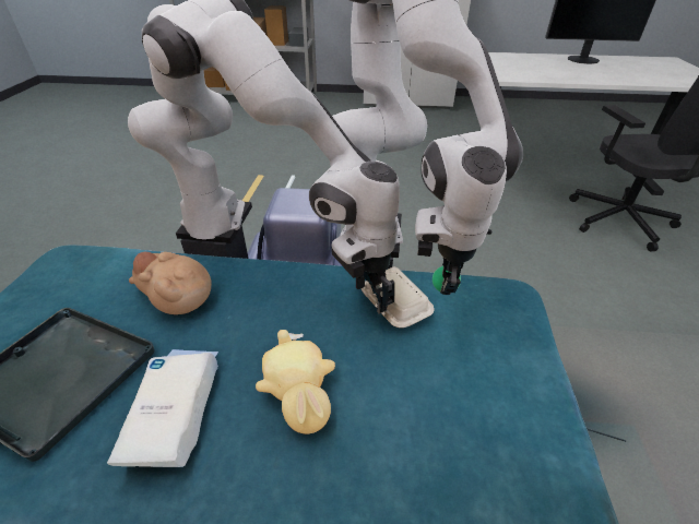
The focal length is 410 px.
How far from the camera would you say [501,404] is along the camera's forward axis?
32.46 inches

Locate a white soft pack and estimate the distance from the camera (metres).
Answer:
[172, 412], 0.732 metres

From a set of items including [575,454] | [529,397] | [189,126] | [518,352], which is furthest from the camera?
[189,126]

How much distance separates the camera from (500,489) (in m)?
0.701

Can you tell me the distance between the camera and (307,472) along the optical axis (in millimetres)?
721

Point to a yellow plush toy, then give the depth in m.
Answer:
(301, 401), 0.732 m

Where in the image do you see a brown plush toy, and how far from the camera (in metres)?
(152, 274), 0.948 metres

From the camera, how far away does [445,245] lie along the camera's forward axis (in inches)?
29.97

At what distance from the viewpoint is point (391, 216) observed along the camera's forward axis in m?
0.782

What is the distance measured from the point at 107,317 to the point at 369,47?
0.873 m

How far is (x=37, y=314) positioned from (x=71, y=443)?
40.4 cm

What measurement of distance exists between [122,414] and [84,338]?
0.247 metres

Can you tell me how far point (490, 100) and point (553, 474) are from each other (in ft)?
2.189

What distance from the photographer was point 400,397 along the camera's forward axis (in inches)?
32.85

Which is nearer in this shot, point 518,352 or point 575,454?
point 575,454

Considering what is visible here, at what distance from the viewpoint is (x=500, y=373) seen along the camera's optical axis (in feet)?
2.887

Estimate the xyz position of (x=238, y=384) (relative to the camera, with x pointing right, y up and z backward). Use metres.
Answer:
(-0.231, -0.256, -0.855)

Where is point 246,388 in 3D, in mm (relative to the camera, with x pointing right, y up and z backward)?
(-214, -261, -850)

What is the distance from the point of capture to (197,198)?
114.6cm

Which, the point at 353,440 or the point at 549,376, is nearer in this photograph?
the point at 353,440

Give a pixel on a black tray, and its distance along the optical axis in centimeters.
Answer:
(82, 347), 92.2 centimeters
